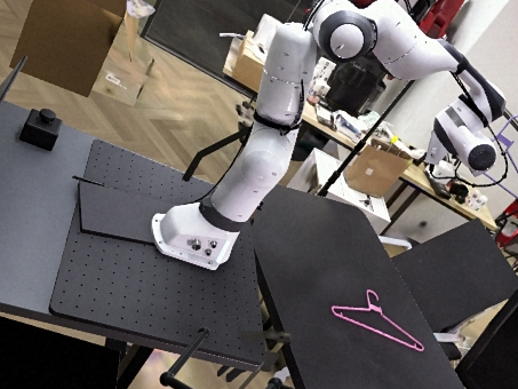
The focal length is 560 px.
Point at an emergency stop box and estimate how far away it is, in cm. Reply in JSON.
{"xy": [38, 131], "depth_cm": 140.2}
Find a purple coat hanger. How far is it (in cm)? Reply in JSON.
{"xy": [509, 142], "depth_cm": 167.3}
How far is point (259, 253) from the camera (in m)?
1.78
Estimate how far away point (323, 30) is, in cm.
112.6
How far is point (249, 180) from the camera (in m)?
1.26
